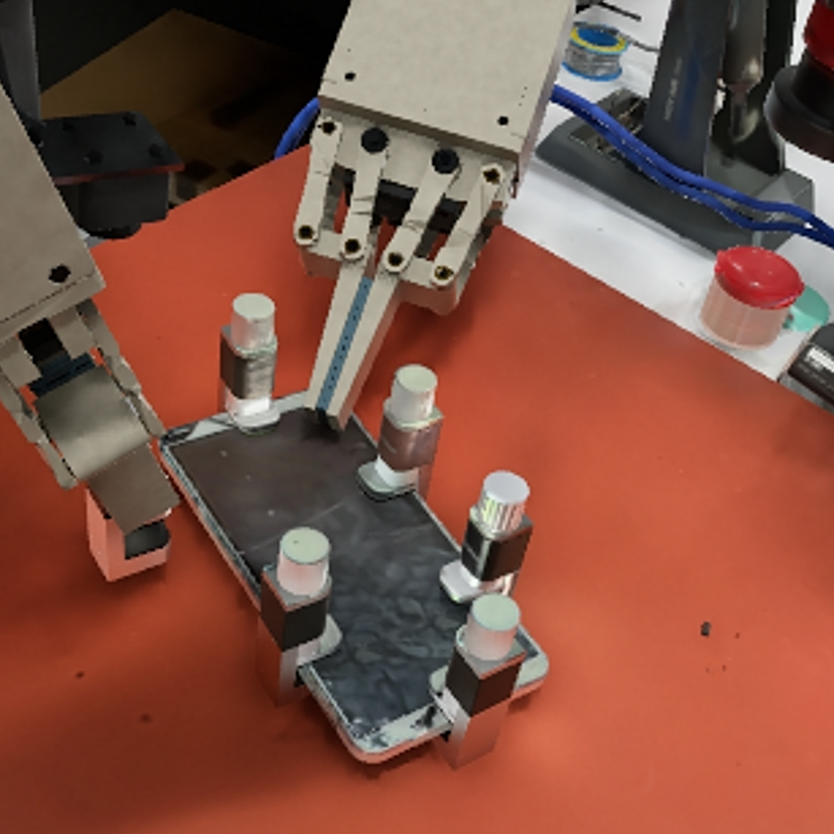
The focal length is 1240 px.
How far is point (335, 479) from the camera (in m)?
0.459
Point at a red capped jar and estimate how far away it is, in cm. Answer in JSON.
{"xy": [723, 313], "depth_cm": 59.2}
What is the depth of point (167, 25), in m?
1.918
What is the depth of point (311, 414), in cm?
46.1
